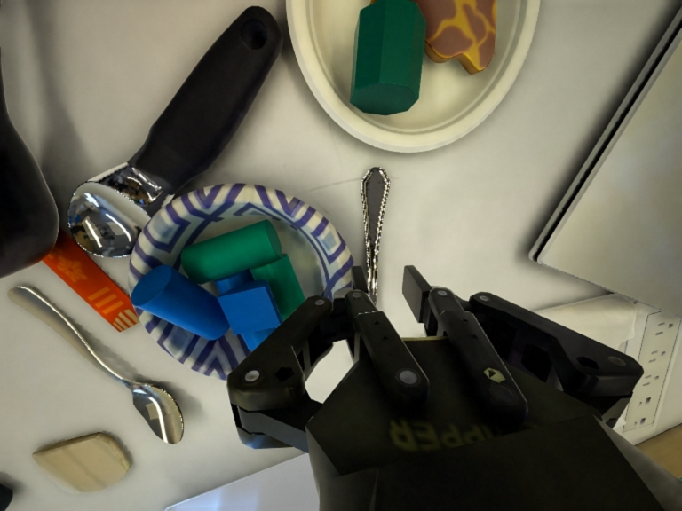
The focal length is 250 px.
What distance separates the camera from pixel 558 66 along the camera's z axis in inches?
7.05

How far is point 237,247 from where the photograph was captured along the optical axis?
164 millimetres

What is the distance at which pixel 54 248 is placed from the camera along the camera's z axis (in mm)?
178

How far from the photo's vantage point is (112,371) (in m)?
0.211

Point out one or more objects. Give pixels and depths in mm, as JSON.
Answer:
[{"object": "black handled utensil", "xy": [229, 77], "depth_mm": 141}, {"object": "green cylinder", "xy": [258, 245], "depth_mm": 164}, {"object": "blue cylinder", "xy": [204, 311], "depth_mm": 169}, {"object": "green block", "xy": [388, 90], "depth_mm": 137}, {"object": "small beige wooden block", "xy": [90, 452], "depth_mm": 240}, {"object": "silver utensil", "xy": [154, 399], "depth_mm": 234}]

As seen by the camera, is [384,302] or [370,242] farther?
[384,302]

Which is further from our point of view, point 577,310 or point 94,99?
point 577,310

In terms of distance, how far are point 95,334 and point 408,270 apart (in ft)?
0.840

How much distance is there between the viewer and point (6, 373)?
21.1cm

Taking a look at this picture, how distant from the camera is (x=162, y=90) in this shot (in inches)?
6.25

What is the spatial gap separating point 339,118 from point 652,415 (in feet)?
1.735

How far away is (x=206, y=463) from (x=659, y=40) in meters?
0.537

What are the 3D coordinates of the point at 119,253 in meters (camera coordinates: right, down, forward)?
(-0.156, -0.002, 0.178)

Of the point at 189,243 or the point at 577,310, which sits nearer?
the point at 189,243

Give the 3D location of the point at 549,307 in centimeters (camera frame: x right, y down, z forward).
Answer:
(20.7, 5.2, 25.1)

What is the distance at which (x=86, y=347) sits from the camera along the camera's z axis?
0.204m

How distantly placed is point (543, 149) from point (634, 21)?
0.306ft

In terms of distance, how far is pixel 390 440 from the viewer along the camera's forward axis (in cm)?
6.3
